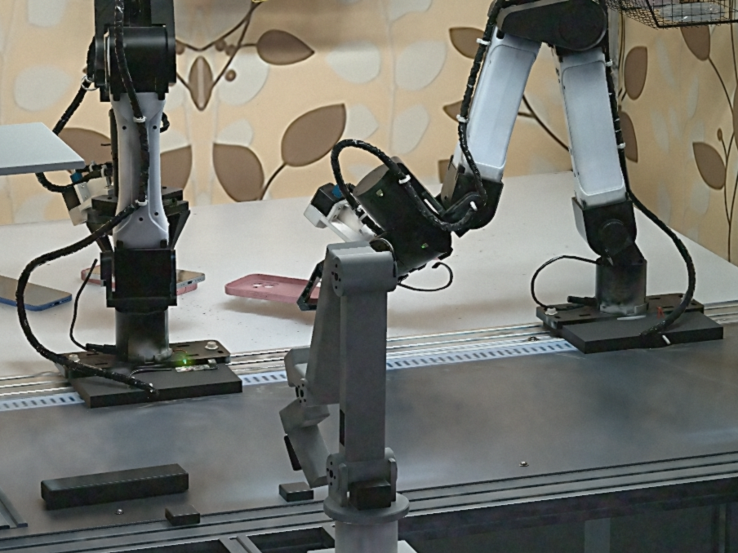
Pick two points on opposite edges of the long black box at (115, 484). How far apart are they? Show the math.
True span: about 15.7 cm
Edge pixels: (40, 494), (188, 475)
Apparent span = sqrt((188 - 40)^2 + (494 - 475)^2) = 149 px
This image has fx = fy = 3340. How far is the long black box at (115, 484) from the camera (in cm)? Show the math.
Distance from the camera = focal length * true span / apparent span = 3340 * 15.7 / 149 = 351.9 cm
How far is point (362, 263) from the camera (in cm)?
308.8
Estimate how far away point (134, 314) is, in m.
3.863
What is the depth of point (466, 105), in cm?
398.6
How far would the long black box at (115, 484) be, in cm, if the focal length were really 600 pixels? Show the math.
Distance from the camera = focal length * true span / apparent span = 600 * 15.7 / 149 = 63.2 cm
